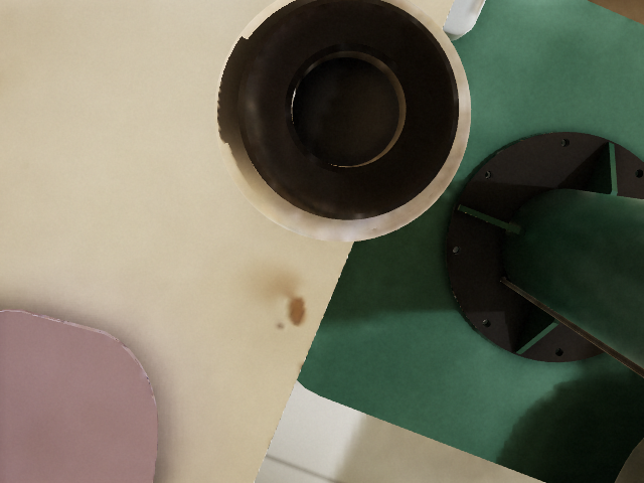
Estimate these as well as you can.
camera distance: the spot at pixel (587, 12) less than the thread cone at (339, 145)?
No.
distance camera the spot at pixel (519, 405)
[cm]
Its depth is about 84.5 cm.
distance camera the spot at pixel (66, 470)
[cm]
I'd say 24.4 cm.
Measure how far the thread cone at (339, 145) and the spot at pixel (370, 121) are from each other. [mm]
I get 6 mm.
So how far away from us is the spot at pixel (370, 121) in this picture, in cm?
It's roughly 12.3 cm from the lens.
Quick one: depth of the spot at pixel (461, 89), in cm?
Looks like 12.7 cm.
